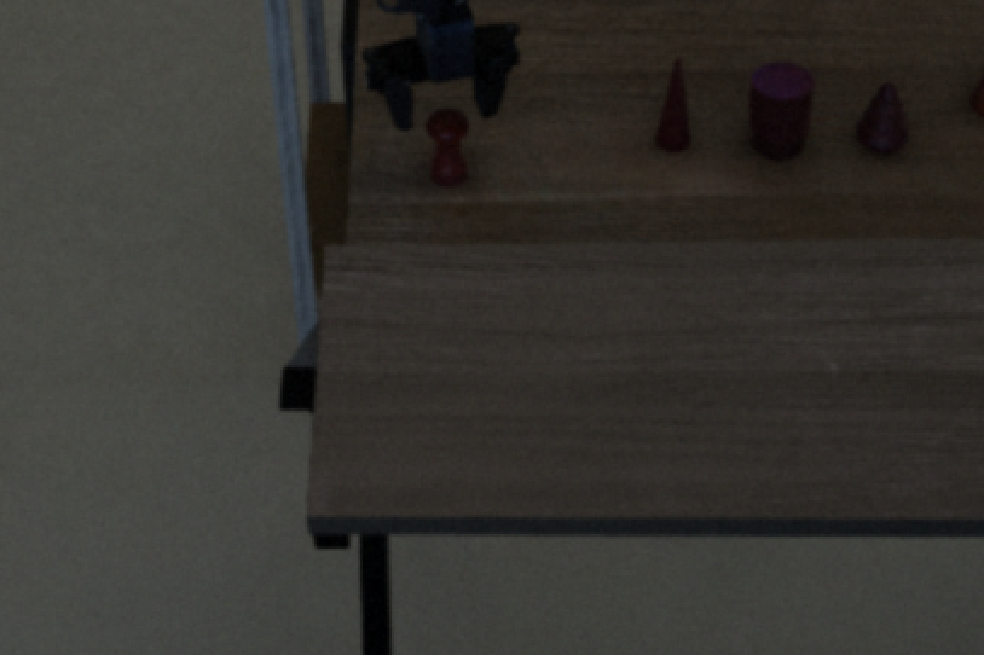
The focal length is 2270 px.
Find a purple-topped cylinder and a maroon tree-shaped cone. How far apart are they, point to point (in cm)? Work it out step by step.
Purple-topped cylinder: pixel (782, 114), depth ≈ 150.3 cm
Maroon tree-shaped cone: pixel (878, 126), depth ≈ 151.5 cm
Offset in the image plane ≈ 6.8 cm
Depth offset = 151.5 - 150.3 = 1.2 cm
Total distance = √(offset in the image plane² + depth offset²) = √(6.8² + 1.2²) = 6.9 cm
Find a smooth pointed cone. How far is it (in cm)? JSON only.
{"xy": [675, 114], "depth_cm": 152.7}
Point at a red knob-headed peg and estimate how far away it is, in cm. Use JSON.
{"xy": [448, 153], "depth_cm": 152.3}
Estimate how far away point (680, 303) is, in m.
1.278
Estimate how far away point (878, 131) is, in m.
1.519
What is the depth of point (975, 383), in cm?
122.0
